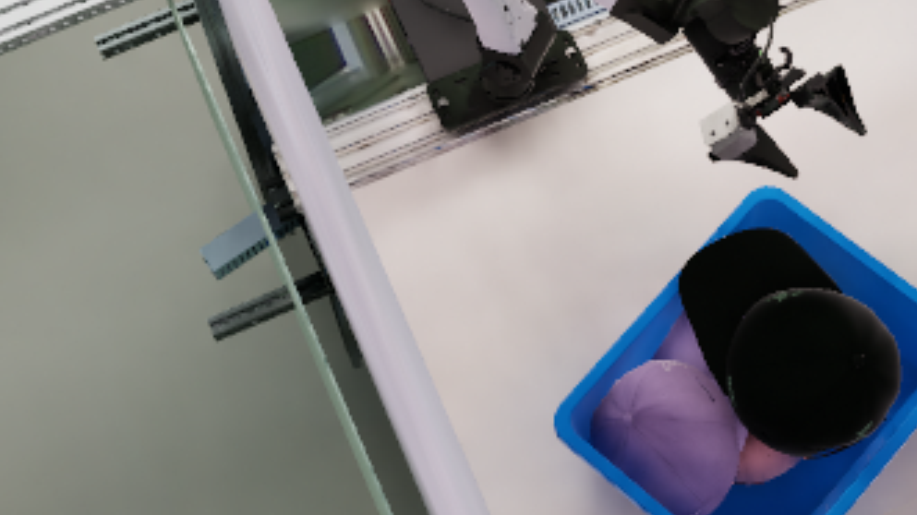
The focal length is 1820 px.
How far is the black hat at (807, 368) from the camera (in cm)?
197.2
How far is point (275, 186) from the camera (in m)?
2.570
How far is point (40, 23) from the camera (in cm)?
243.3
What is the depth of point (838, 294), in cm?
200.4
